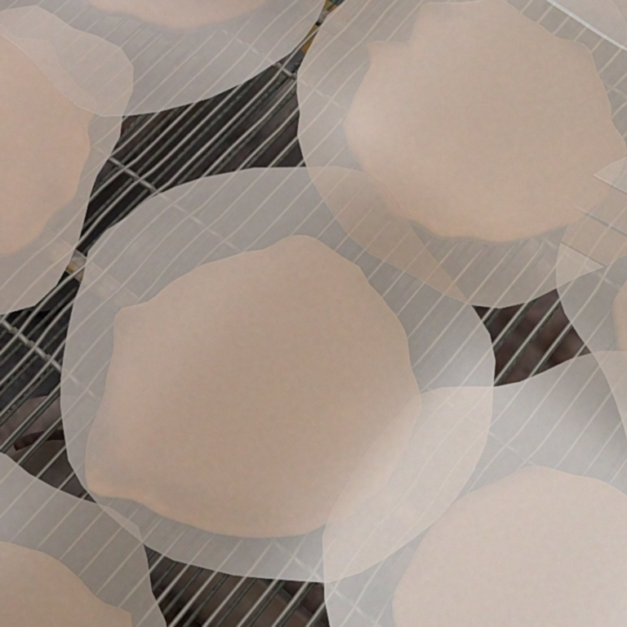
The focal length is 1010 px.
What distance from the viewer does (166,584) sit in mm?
614

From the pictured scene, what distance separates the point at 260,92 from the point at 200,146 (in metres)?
0.364

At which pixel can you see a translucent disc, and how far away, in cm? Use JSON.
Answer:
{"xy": [234, 304], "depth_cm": 30.6}

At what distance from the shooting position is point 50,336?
720 millimetres

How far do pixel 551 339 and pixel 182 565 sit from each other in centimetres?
28.4

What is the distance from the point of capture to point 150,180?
66.9 cm

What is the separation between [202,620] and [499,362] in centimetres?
24.5

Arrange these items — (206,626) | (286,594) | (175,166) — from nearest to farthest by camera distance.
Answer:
(206,626) < (286,594) < (175,166)

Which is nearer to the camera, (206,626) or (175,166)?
(206,626)

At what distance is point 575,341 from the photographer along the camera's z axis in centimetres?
67.3

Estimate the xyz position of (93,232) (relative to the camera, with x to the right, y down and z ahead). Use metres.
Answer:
(-0.141, -0.052, 0.645)

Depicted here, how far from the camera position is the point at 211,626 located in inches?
24.06

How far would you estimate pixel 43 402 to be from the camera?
11.99 inches

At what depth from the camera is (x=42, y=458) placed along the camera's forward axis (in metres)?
0.487

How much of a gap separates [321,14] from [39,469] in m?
0.264

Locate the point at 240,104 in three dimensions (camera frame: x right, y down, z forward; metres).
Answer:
(-0.052, -0.149, 0.719)

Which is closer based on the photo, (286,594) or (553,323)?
(286,594)

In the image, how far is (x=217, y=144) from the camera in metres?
0.367
